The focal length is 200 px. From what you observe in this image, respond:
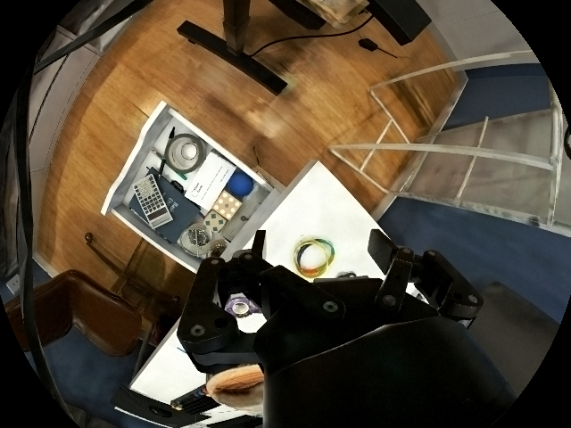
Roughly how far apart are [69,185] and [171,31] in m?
1.099

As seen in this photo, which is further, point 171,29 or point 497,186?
point 171,29

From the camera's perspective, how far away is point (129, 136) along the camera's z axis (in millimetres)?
801

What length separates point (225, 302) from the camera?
10.5 cm

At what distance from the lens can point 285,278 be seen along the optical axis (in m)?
0.086

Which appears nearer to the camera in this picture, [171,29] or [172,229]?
[172,229]

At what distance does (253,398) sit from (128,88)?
4.526 feet

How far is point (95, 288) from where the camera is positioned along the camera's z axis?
505 millimetres

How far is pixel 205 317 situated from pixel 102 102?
133.9 cm

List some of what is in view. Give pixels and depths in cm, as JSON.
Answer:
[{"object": "brown office chair", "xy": [119, 318], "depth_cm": 59.8}, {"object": "yellow wristband", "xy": [300, 244], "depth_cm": 32.6}, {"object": "blue notebook", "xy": [179, 212], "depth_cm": 49.0}, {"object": "calculator", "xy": [150, 203], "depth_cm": 45.2}]

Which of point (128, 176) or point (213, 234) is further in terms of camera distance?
point (213, 234)

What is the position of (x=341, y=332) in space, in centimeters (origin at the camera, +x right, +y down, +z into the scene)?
(2.0, 4.3, 6.4)

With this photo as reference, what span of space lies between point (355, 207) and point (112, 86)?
4.311ft

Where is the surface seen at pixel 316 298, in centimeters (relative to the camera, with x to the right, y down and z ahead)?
(1.2, 3.3, 7.4)

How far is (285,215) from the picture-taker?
0.316 metres

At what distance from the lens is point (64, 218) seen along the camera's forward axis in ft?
2.588

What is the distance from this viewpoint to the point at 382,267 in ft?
0.437

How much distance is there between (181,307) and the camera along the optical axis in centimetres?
116.4
